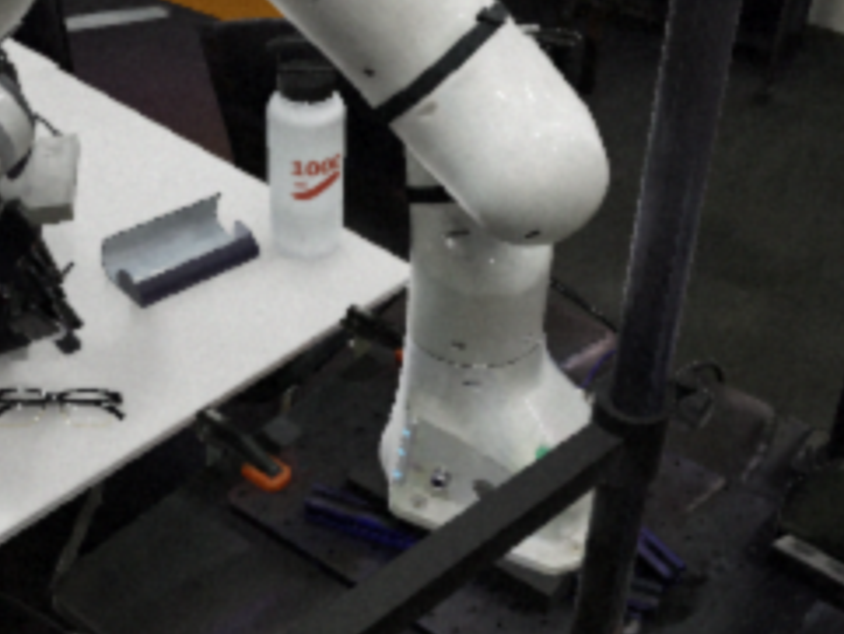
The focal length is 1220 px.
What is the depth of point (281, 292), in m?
1.467
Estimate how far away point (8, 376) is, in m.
1.305
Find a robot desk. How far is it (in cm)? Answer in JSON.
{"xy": [271, 576], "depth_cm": 100.3}
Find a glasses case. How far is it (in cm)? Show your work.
Pixel: (124, 260)
Edges: (109, 279), (241, 221)
Apparent span = √((241 - 109)² + (279 - 221)²) = 144 px
True span ≈ 17.7 cm
Depth = focal length · true span / apparent span = 1220 · 17.7 / 144 = 150.0 cm
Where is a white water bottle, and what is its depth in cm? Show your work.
Pixel: (306, 211)
Edges: (270, 176), (343, 176)
Apparent span = 343 - 270 = 73 px
True span ≈ 8.7 cm
Depth = focal length · true span / apparent span = 1220 · 8.7 / 73 = 145.4 cm
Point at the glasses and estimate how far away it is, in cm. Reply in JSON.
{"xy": [15, 415], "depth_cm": 123.3}
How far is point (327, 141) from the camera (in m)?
1.443
